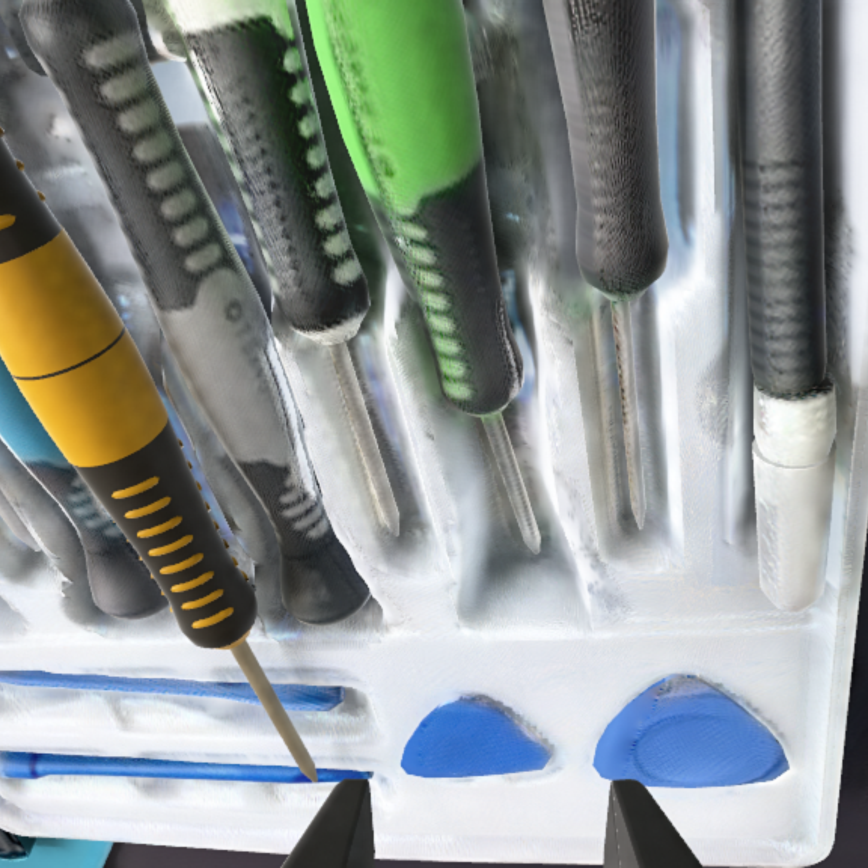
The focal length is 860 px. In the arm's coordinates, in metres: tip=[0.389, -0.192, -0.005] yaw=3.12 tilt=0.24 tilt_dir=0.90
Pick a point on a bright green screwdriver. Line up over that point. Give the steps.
Bright green screwdriver: at (422, 74)
Going straight down, the gripper lands at: (535, 493)
Offset right in the picture ≈ -0.011 m
Offset up in the picture ≈ 0.068 m
Picture right, in the arm's axes = (cos(yaw), sin(yaw)) = (cos(3.12), sin(3.12)) = (-1.000, 0.022)
Picture up, in the arm's axes = (-sin(yaw), cos(yaw)) = (-0.022, -1.000)
Move = offset right × picture right + offset up × picture up = -0.011 × (-1.000, 0.022) + 0.068 × (-0.022, -1.000) = (0.010, -0.068) m
New position = tip + move = (0.389, -0.192) + (0.010, -0.068) = (0.399, -0.260) m
Length of the move = √(0.010² + (-0.068)²) = 0.069 m
Lined up before moving (within 0.02 m)? 0.069 ≥ 0.02, so no
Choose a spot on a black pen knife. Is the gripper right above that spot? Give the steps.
Black pen knife: at (793, 119)
Going straight down, the gripper lands at: (535, 493)
Offset right in the picture ≈ 0.026 m
Offset up in the picture ≈ 0.064 m
Picture right, in the arm's axes = (cos(yaw), sin(yaw)) = (cos(3.12), sin(3.12)) = (-1.000, 0.022)
Picture up, in the arm's axes = (-sin(yaw), cos(yaw)) = (-0.022, -1.000)
Move = offset right × picture right + offset up × picture up = 0.026 × (-1.000, 0.022) + 0.064 × (-0.022, -1.000) = (-0.027, -0.063) m
New position = tip + move = (0.389, -0.192) + (-0.027, -0.063) = (0.362, -0.255) m
Length of the move = √((-0.027)² + (-0.063)²) = 0.069 m
Lined up (within 0.02 m)? 0.069 ≥ 0.02, so no
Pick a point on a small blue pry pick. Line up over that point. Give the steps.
Small blue pry pick: at (470, 740)
Going straight down, the gripper lands at: (535, 493)
Offset right in the picture ≈ -0.008 m
Offset up in the picture ≈ -0.048 m
Picture right, in the arm's axes = (cos(yaw), sin(yaw)) = (cos(3.12), sin(3.12)) = (-1.000, 0.022)
Picture up, in the arm's axes = (-sin(yaw), cos(yaw)) = (-0.022, -1.000)
Move = offset right × picture right + offset up × picture up = -0.008 × (-1.000, 0.022) + (-0.048) × (-0.022, -1.000) = (0.009, 0.048) m
New position = tip + move = (0.389, -0.192) + (0.009, 0.048) = (0.398, -0.144) m
Length of the move = √(0.009² + 0.048²) = 0.049 m
Lined up before moving (within 0.02 m)? 0.049 ≥ 0.02, so no
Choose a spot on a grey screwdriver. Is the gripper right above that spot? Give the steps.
Grey screwdriver: at (98, 86)
Going straight down, the gripper lands at: (535, 493)
Offset right in the picture ≈ -0.047 m
Offset up in the picture ≈ 0.065 m
Picture right, in the arm's axes = (cos(yaw), sin(yaw)) = (cos(3.12), sin(3.12)) = (-1.000, 0.022)
Picture up, in the arm's axes = (-sin(yaw), cos(yaw)) = (-0.022, -1.000)
Move = offset right × picture right + offset up × picture up = -0.047 × (-1.000, 0.022) + 0.065 × (-0.022, -1.000) = (0.046, -0.066) m
New position = tip + move = (0.389, -0.192) + (0.046, -0.066) = (0.435, -0.258) m
Length of the move = √(0.046² + (-0.066)²) = 0.080 m
Lined up (within 0.02 m)? 0.080 ≥ 0.02, so no
